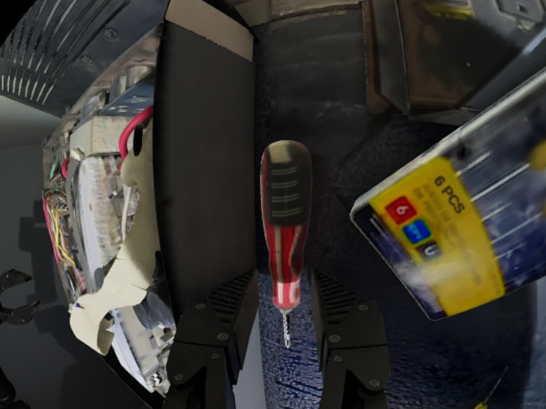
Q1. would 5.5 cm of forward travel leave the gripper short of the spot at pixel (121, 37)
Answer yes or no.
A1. No

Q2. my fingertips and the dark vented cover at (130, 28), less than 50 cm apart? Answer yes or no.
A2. Yes

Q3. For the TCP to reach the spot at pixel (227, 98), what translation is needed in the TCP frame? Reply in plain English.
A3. Approximately 3.6 cm to the left, 12.4 cm up and 0.8 cm forward.

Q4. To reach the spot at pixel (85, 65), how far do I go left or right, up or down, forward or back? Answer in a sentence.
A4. The spot at pixel (85, 65) is 23.3 cm to the left, 22.3 cm up and 5.4 cm forward.

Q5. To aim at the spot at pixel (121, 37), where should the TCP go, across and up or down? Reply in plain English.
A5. 15.0 cm to the left and 21.6 cm up to line up with the spot at pixel (121, 37).

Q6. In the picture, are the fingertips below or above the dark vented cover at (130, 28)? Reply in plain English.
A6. In the picture, the fingertips are below the dark vented cover at (130, 28).

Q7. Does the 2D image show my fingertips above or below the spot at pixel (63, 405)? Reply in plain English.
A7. The fingertips appear above the spot at pixel (63, 405) in the 2D image.

